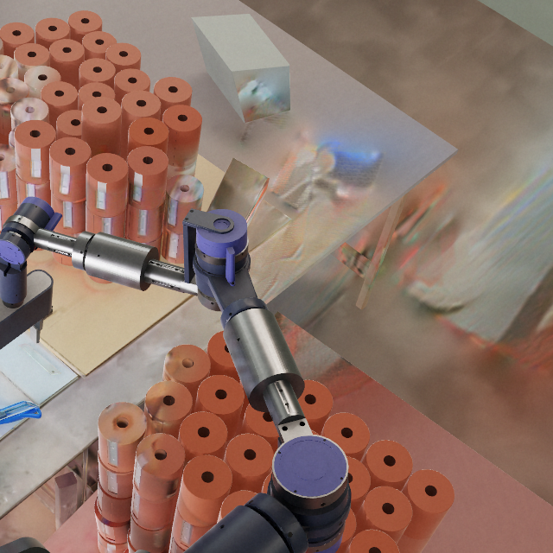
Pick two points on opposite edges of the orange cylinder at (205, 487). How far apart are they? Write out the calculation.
True span ≈ 12.3 cm
Endpoints: (197, 526), (212, 455)
Apparent span = √((212 - 197)² + (526 - 455)²) = 73 px
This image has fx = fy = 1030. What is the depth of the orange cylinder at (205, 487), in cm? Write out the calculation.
Depth = focal length · true span / apparent span = 1030 · 12.3 / 73 = 173.5 cm
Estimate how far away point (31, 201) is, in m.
1.662
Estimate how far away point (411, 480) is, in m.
1.665
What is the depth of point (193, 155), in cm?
209.2
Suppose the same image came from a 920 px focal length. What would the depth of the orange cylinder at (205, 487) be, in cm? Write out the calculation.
Depth = focal length · true span / apparent span = 920 · 12.3 / 73 = 155.0 cm
